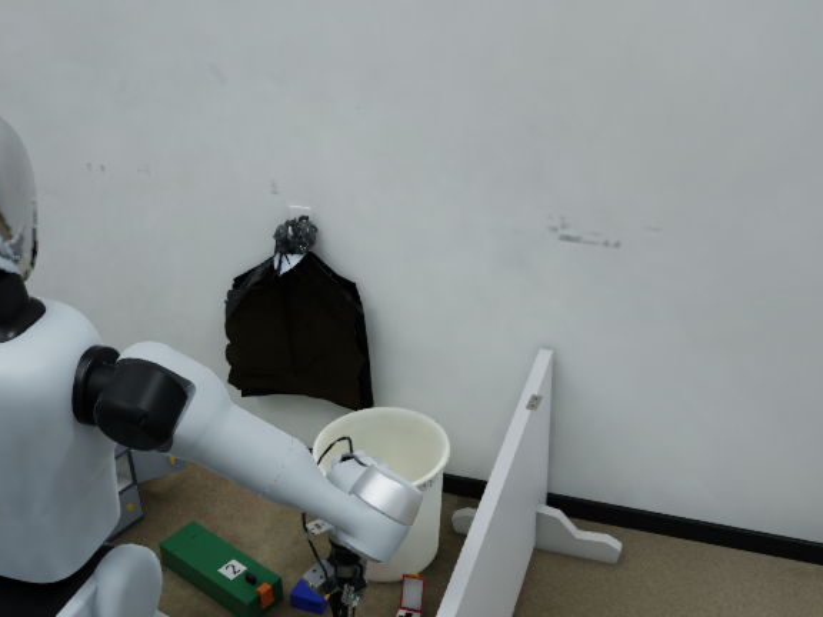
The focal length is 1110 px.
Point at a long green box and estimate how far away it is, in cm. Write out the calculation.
Location: (196, 559)
Opposite edges: (205, 594), (236, 548)
Size in the image = sqrt((236 - 205)**2 + (594 - 548)**2) = 55 px
Real size ~ 10.4 cm
Distance = focal length * real size / size in the image = 1110 * 10.4 / 55 = 209.9 cm
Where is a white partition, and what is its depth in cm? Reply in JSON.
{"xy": [502, 566], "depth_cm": 189.3}
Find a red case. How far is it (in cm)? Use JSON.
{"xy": [413, 603], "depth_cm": 208.3}
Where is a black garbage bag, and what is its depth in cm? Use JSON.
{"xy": [282, 303], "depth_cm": 221.9}
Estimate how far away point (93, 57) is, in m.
2.142
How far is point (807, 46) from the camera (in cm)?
172.2
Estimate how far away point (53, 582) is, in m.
1.521
